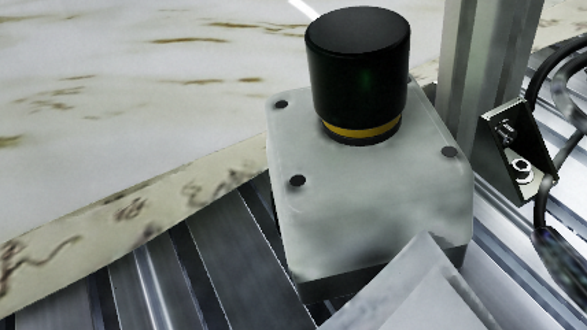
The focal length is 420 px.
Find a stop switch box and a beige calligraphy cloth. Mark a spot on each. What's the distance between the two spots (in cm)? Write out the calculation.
Stop switch box: at (355, 175), depth: about 14.7 cm
Beige calligraphy cloth: at (14, 271), depth: about 19.2 cm
Gap in the image plane: about 16.0 cm
Depth gap = 19.2 - 14.7 = 4.5 cm
Total distance = sqrt(gap in the image plane^2 + depth gap^2) = sqrt(16.0^2 + 4.5^2) = 16.6 cm
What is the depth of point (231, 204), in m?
0.221
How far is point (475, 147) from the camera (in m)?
0.213
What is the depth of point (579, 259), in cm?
16.6
